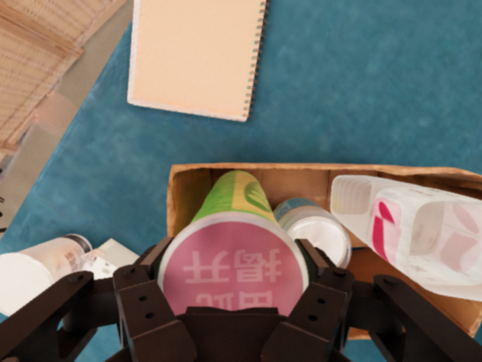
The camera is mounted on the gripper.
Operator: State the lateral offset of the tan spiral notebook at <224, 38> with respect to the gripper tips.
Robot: left by 1.5 centimetres
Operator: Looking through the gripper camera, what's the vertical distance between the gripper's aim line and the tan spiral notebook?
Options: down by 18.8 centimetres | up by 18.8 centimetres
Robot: up by 18.8 centimetres
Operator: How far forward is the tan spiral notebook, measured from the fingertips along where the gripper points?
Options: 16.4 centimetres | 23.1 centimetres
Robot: 16.4 centimetres
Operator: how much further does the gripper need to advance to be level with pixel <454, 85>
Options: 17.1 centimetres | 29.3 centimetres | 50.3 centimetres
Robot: 17.1 centimetres
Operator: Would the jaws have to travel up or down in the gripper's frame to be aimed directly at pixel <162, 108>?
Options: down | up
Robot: up
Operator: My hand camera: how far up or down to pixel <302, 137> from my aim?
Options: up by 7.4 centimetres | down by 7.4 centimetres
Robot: up by 7.4 centimetres
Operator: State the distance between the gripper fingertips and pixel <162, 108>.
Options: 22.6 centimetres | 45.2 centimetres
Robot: 22.6 centimetres
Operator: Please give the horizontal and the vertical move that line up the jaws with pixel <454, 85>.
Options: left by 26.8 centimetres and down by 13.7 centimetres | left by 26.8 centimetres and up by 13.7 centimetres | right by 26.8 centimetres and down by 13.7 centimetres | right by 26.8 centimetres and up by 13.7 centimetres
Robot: right by 26.8 centimetres and up by 13.7 centimetres
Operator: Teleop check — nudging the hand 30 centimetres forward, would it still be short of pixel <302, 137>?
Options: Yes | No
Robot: No
